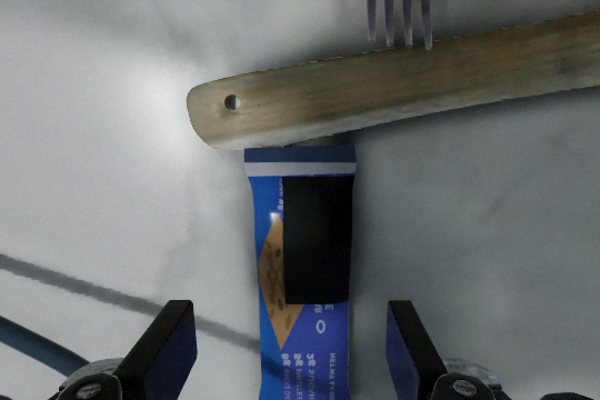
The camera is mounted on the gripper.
Query: How big is the gap between the gripper tips and the fork at (x=428, y=35), in cm?
Result: approximately 10.0 cm
Query: Is the wooden utensil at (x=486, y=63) left or right of the robot hand?
Result: right
Query: Please check if the fingers are aligned to pixel (x=291, y=348) within 3 cm.
Result: no
Query: Pixel (x=60, y=120), left or right of the fingertips, and how much, in cm?
Result: 11.0 cm left
Query: Compute the displacement from the fingertips to pixel (x=102, y=171) in the end-effector frame. Measure in cm.
Result: 9.3 cm left / 3.9 cm up / 6.5 cm forward
